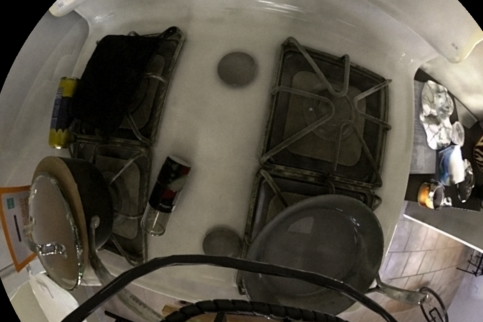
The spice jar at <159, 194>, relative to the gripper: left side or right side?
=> left
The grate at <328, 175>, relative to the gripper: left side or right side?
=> right
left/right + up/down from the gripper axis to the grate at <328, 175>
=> right by 10.8 cm, up by 16.2 cm
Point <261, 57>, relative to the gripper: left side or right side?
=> right
